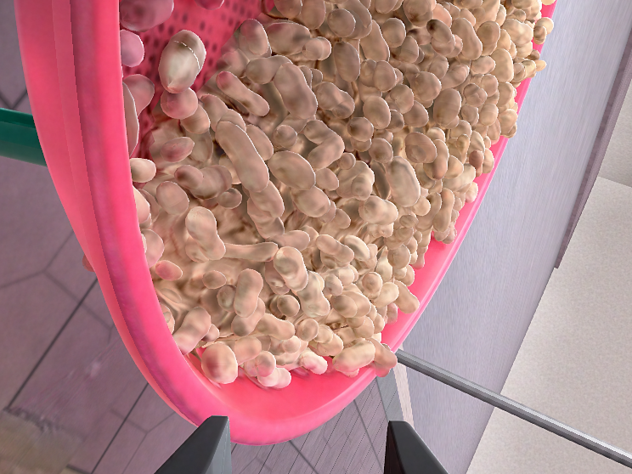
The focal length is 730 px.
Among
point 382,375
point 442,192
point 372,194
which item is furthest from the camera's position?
point 382,375

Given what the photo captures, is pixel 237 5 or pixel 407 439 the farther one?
pixel 237 5

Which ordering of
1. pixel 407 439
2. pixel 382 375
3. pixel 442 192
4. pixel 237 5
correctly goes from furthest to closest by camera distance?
pixel 382 375, pixel 442 192, pixel 237 5, pixel 407 439

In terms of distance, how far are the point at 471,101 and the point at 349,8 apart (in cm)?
9.9

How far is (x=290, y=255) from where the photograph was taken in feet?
1.009

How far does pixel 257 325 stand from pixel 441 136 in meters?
0.147

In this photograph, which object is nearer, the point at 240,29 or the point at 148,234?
the point at 148,234

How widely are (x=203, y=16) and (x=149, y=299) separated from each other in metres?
0.127

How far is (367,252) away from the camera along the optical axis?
1.174 ft

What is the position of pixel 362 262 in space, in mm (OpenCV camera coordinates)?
(25, 14, 397)

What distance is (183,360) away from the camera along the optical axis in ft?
0.774

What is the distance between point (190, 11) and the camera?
0.896 ft

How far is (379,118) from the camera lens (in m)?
0.340

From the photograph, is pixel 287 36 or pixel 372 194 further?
pixel 372 194

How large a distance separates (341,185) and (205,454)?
0.253 m

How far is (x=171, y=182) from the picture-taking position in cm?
27.8

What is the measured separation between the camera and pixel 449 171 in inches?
15.27

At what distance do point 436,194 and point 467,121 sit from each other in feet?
0.162

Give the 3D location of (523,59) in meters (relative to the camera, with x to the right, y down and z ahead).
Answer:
(0.137, -0.117, 0.482)

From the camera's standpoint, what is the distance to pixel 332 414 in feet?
1.320

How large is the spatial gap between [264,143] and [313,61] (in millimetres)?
56

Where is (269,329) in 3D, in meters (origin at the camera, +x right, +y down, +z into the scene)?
(-0.021, 0.041, 0.330)

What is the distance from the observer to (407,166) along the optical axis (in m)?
0.354
